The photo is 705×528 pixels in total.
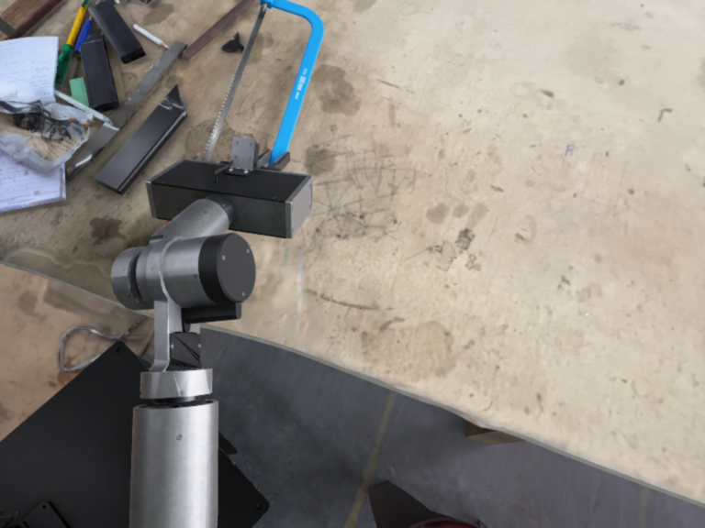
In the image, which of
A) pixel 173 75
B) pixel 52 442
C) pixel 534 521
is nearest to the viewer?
pixel 173 75

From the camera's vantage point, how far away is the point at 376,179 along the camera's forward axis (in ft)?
2.309

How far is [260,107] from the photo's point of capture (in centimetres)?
74.8

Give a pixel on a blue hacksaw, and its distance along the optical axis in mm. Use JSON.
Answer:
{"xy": [316, 41], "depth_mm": 729}

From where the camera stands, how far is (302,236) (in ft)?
2.177

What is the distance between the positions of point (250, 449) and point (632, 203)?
1105 millimetres

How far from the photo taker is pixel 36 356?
1.388 m

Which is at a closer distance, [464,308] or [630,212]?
[464,308]

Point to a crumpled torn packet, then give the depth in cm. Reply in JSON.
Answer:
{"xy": [37, 124], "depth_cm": 68.8}

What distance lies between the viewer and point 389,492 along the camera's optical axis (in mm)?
1160

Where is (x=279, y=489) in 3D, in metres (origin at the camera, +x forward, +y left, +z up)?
(1.282, 0.196, -0.606)

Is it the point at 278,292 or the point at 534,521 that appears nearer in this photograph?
the point at 278,292

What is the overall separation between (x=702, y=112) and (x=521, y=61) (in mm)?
298

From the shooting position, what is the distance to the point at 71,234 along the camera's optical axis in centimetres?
65.4

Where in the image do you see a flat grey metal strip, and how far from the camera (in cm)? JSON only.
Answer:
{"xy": [128, 105], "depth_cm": 73.4}

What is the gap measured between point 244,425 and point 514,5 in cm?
119.6

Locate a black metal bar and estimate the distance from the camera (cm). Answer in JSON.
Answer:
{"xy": [140, 141], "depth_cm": 69.6}

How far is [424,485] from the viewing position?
51.07 inches

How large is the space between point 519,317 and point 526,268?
0.241 ft

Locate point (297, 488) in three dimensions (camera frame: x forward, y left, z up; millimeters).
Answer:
(1285, 147, -603)

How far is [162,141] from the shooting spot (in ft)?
2.308
